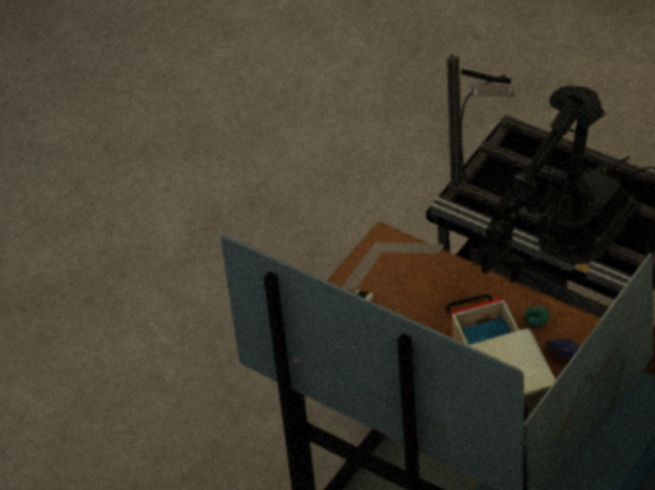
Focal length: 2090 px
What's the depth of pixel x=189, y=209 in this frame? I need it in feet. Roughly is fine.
roughly 18 feet

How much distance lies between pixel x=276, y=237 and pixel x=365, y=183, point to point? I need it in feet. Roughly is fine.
roughly 1 foot

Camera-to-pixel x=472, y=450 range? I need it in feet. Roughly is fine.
roughly 14 feet

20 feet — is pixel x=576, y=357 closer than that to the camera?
yes

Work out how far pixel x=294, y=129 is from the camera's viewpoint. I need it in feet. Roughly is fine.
roughly 19 feet

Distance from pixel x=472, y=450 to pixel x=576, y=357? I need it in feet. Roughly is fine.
roughly 1 foot

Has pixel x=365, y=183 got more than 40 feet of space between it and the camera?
no

